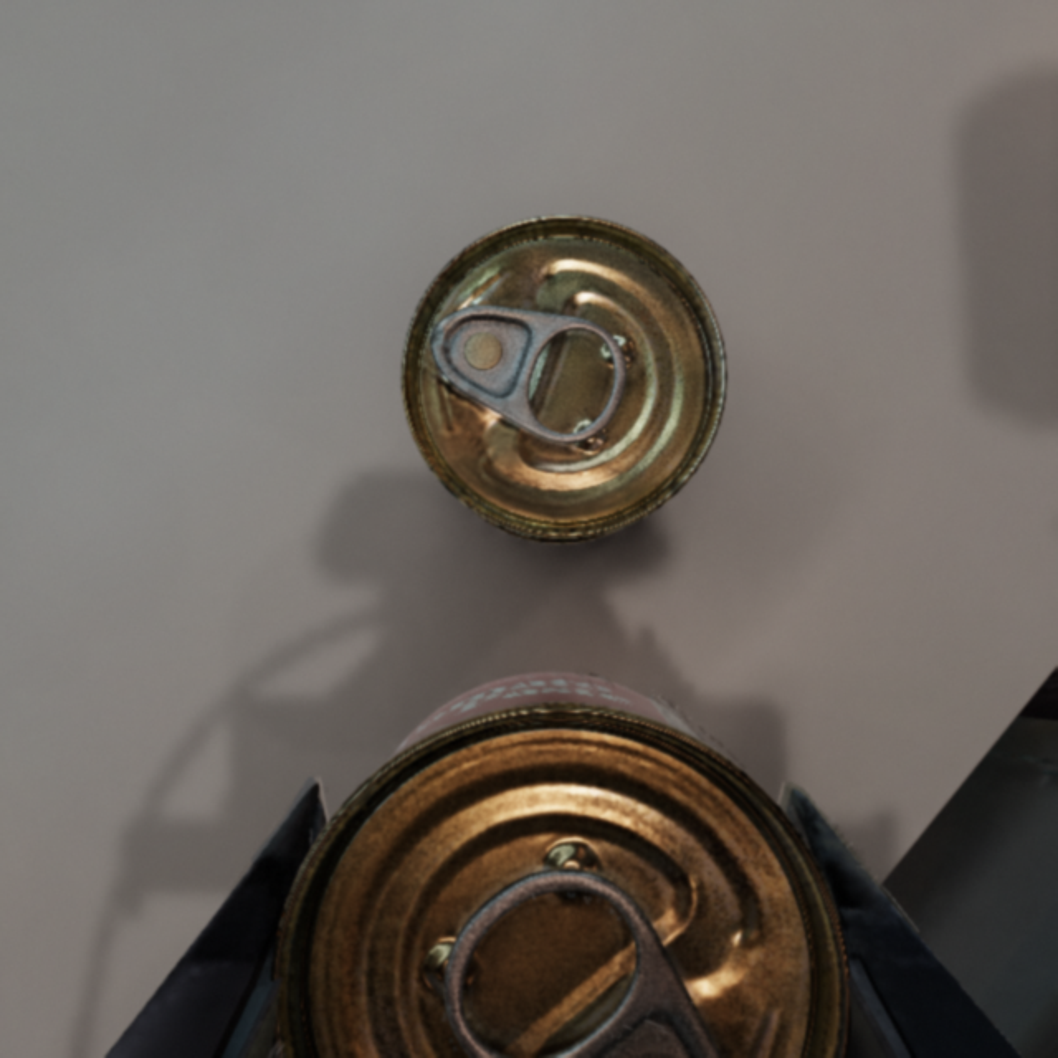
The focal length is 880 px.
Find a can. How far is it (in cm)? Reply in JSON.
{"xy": [605, 392], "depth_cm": 15.1}
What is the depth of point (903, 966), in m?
0.08
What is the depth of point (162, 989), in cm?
7.9
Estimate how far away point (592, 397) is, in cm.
15.1
